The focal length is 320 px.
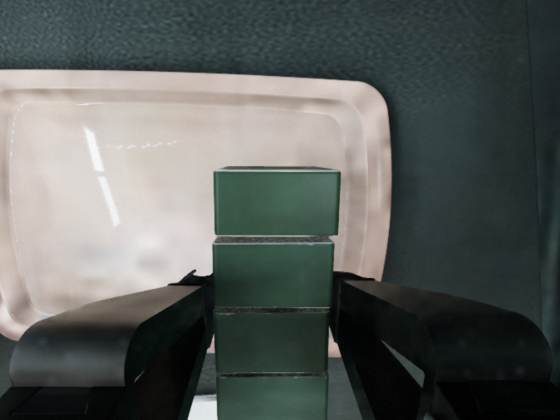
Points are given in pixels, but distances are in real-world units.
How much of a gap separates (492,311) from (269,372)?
0.068 metres

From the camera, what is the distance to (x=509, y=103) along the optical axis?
0.592 ft

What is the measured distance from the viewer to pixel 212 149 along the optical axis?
174mm

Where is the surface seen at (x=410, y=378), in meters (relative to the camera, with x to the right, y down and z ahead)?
(0.036, 0.047, 0.089)

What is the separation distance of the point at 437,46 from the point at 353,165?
0.075 metres

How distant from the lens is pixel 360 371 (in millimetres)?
90

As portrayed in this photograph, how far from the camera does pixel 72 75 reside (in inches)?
6.32

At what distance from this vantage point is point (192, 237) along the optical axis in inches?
7.12

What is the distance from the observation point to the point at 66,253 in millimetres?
180

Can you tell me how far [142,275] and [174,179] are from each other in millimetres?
60

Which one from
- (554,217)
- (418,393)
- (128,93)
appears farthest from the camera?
(554,217)

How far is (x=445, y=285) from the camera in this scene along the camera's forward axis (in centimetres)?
19.5

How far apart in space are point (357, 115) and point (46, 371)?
15.7 cm

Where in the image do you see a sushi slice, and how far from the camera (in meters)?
[265,407], 0.104 meters

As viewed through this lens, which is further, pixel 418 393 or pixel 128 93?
pixel 128 93

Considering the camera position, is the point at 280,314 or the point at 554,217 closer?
the point at 280,314

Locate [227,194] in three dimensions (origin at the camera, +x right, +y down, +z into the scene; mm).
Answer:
(-16, -4, 94)

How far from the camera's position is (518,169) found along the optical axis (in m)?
0.186
